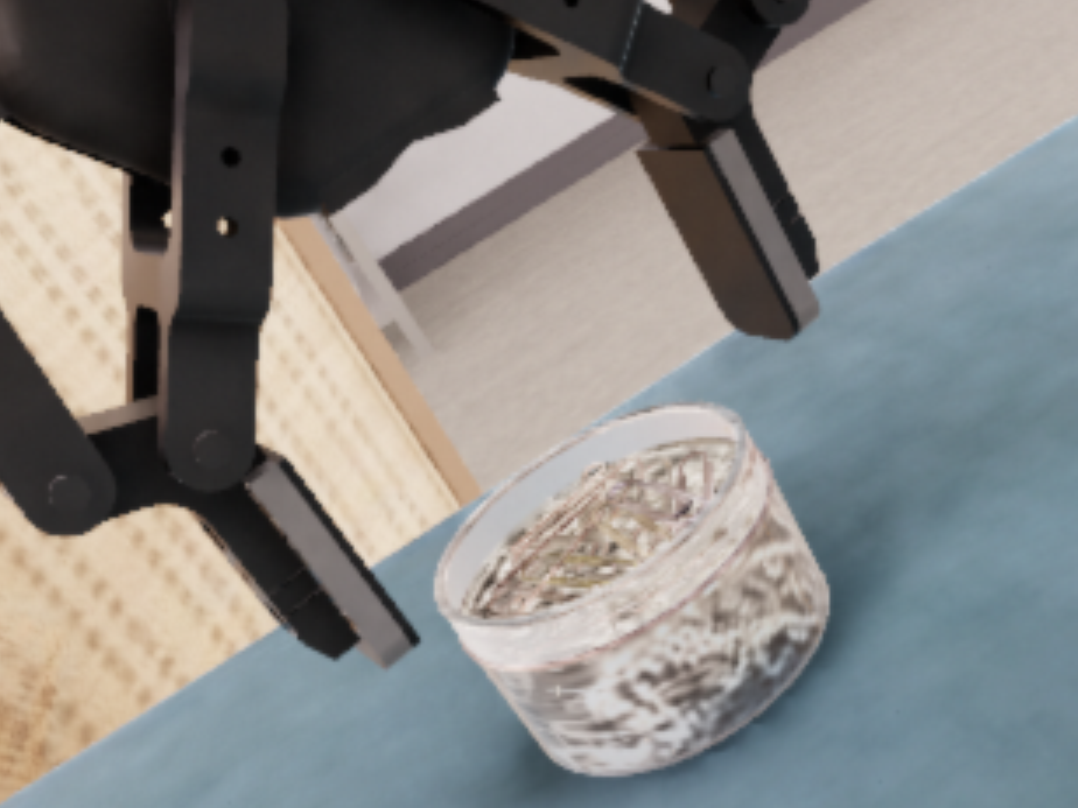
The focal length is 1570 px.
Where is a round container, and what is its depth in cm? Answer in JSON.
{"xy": [628, 673], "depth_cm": 24.7}
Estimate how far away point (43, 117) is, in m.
0.20
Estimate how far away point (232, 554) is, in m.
0.23
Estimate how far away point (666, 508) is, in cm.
27.1
